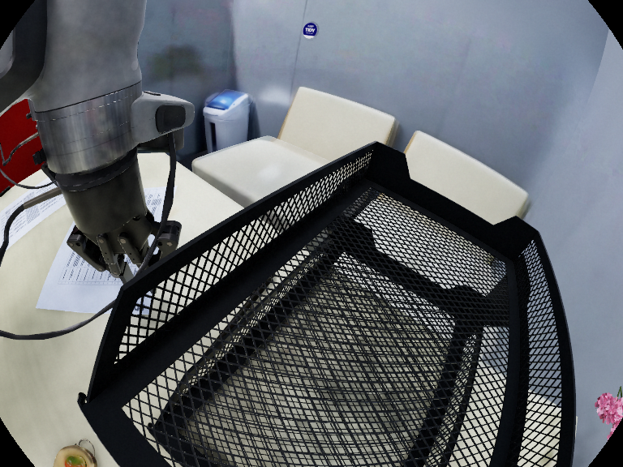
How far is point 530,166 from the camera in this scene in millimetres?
879

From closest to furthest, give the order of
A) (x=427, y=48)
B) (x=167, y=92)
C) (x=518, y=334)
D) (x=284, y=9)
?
(x=518, y=334)
(x=427, y=48)
(x=284, y=9)
(x=167, y=92)

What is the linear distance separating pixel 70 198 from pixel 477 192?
1.367 m

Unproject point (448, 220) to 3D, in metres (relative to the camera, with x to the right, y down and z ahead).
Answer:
(0.176, -0.016, 0.286)

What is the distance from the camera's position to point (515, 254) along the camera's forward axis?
246 mm

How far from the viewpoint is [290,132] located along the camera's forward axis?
60.07 inches

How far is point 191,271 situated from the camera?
0.315m

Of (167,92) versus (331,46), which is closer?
(331,46)

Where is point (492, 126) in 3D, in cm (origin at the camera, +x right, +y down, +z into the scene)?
(89.5, -52.7, 92.5)

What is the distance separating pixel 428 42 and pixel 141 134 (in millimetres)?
1353

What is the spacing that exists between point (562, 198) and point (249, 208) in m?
1.211

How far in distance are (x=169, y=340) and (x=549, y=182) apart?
1.485m

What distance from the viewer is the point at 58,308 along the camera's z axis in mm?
209

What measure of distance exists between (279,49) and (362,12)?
64.6cm

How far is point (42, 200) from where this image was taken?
0.390ft

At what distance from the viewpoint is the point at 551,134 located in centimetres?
73.3

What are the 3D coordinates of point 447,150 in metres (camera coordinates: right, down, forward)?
(0.686, -0.420, 1.083)

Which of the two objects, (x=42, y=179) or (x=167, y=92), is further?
(x=167, y=92)

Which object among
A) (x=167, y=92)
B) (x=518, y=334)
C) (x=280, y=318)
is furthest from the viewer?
(x=167, y=92)

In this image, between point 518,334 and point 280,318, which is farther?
point 280,318

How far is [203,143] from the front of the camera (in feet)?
6.565

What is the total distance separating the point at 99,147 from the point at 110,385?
144 mm

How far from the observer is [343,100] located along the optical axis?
133.0cm
